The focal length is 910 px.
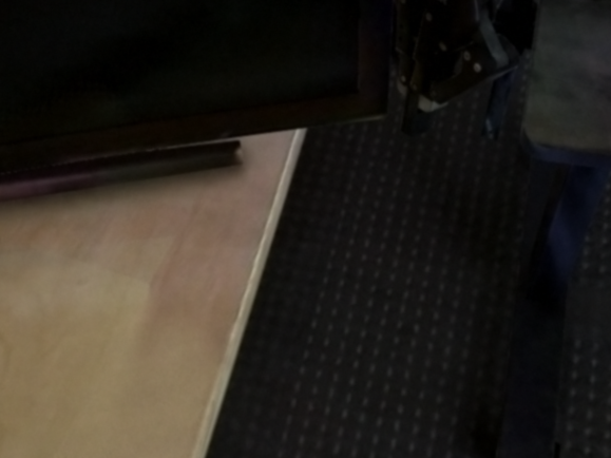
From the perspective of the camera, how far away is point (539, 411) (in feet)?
4.18

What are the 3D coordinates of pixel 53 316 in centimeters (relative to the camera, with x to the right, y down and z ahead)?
(-16.7, 5.8, 58.9)

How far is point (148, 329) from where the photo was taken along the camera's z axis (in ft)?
1.91

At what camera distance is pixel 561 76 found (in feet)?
2.40

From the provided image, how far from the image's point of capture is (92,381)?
0.56 m

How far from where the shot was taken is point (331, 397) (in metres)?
1.37

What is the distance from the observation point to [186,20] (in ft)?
1.48

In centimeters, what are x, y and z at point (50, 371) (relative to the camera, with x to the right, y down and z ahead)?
(-16.3, 9.2, 56.6)

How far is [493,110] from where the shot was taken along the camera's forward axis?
0.94 meters

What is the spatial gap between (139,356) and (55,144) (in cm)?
15.4

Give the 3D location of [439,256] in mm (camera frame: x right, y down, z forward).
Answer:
(210, 46, 1507)

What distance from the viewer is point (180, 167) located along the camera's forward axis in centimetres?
64.5

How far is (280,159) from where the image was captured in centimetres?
65.8
